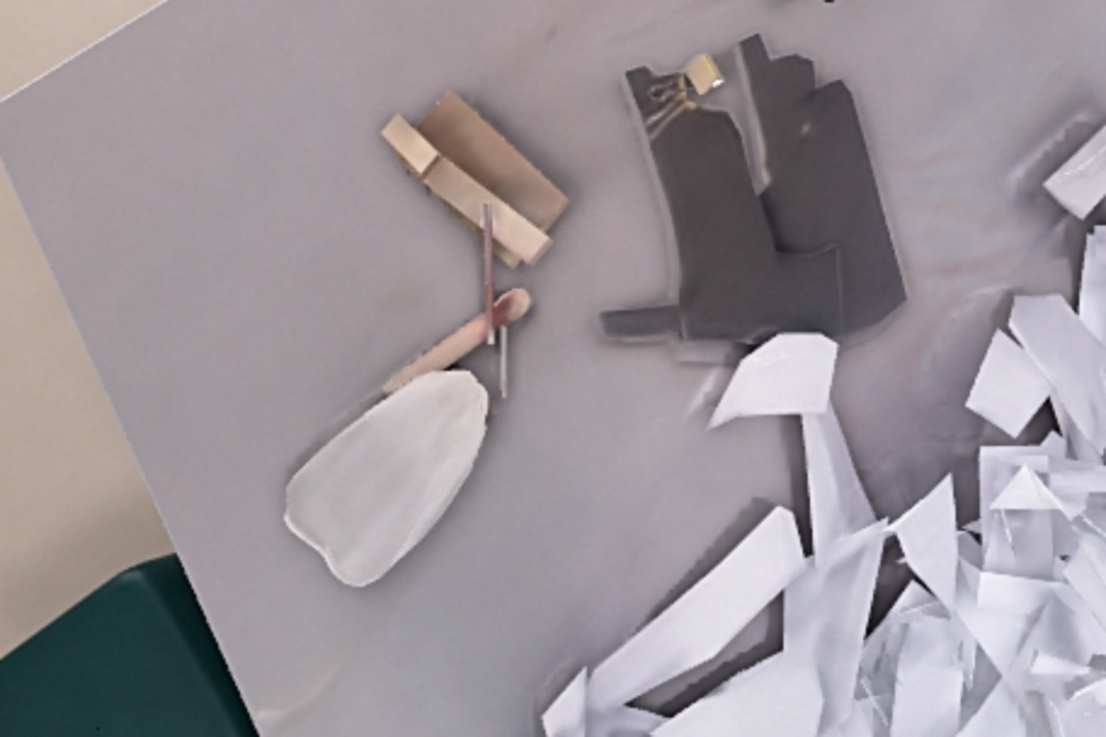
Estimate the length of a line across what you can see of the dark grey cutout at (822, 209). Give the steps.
Real size: about 23.9 cm
Edge pixels: (781, 58), (856, 333)
Size in the image = sqrt((856 - 781)^2 + (333 - 58)^2) = 285 px
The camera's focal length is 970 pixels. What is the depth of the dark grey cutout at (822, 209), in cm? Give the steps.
Distance from the camera = focal length * real size / size in the image = 970 * 23.9 / 285 = 81.3 cm
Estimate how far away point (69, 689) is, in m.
1.11
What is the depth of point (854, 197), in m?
0.79
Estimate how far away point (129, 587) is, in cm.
111.3
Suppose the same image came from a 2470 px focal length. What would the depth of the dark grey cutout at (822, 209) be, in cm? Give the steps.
Distance from the camera = focal length * real size / size in the image = 2470 * 23.9 / 285 = 207.1 cm
